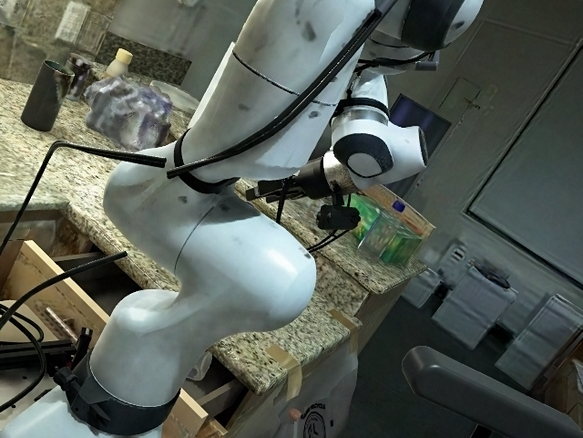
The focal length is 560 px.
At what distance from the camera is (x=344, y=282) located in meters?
1.407

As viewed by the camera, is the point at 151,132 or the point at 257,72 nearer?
the point at 257,72

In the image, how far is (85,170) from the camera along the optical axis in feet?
4.368

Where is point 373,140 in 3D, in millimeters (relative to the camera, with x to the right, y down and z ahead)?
(127, -123, 871)

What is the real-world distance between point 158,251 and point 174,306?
59 mm

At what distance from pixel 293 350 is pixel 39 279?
1.620 feet

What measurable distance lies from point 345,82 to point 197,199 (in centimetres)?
18.2

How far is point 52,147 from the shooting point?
66.9 centimetres

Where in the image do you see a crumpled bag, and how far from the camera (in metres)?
(130, 121), 1.546 metres

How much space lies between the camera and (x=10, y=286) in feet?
3.430

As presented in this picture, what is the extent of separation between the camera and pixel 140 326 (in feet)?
1.921

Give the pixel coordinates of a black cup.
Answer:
(55, 84)

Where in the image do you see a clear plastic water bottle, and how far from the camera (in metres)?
(383,236), 1.440 metres

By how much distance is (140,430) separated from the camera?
624 millimetres

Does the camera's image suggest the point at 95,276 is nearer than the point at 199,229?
No

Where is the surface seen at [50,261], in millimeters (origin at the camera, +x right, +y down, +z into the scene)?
(-436, 77, 1012)

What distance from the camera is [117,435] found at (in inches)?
24.09

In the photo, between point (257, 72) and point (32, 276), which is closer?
point (257, 72)

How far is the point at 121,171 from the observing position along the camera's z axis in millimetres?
580

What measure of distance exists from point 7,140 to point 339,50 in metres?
1.035
